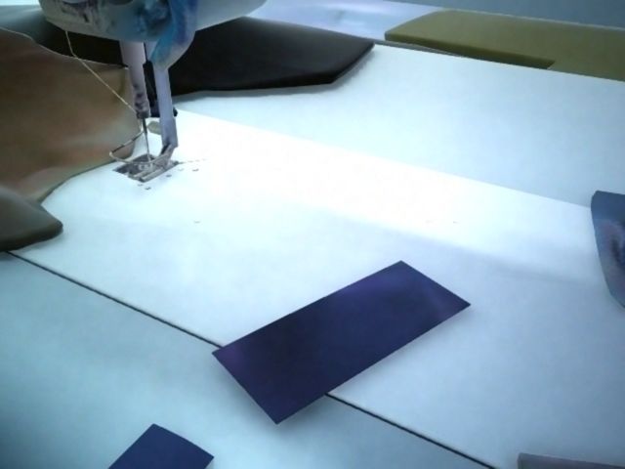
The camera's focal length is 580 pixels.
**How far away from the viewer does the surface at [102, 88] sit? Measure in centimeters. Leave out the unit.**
35.3

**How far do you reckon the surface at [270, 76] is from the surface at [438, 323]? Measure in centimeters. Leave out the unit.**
29.0

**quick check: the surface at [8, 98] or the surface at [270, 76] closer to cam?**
surface at [8, 98]

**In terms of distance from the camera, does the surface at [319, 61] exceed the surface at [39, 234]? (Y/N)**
Y

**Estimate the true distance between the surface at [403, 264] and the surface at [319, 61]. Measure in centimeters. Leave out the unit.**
27.4

